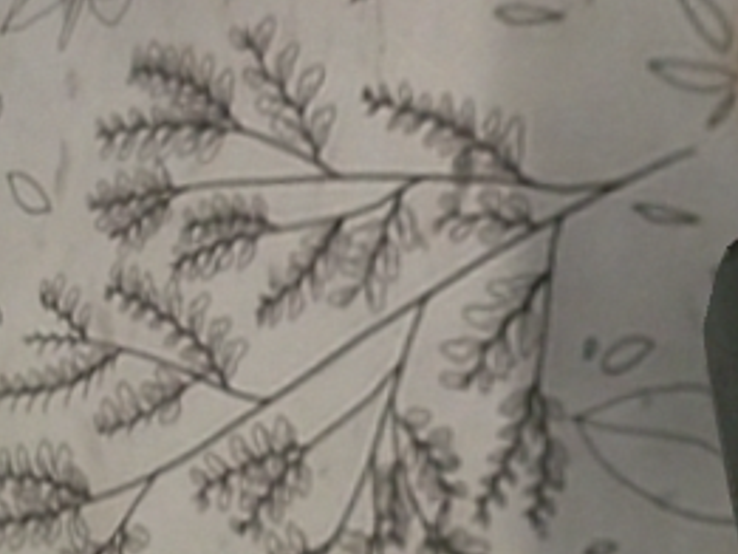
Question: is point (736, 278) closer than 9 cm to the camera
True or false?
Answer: False

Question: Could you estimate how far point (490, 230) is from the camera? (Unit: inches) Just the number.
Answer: 8.9

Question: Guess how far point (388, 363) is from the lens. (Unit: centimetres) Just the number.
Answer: 23.3

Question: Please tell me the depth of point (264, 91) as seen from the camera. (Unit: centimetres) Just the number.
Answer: 25.0

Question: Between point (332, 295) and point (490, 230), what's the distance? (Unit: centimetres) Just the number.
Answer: 2.4

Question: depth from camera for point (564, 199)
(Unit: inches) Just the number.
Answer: 8.7

